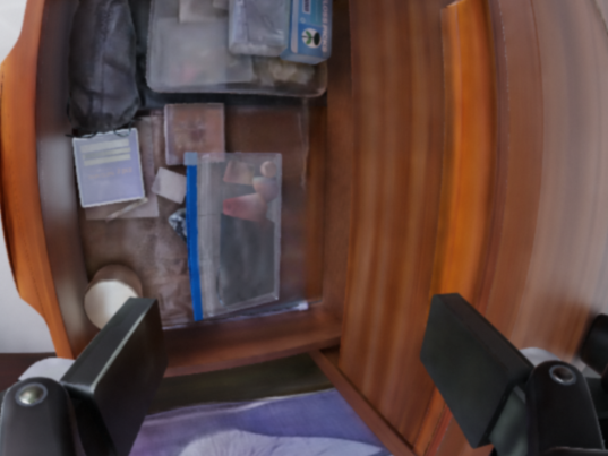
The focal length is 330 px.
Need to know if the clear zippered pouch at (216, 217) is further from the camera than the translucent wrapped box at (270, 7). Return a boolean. True
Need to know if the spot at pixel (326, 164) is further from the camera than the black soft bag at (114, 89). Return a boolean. True
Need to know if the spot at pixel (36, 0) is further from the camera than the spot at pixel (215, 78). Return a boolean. False
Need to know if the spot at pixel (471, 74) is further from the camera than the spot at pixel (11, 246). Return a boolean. False
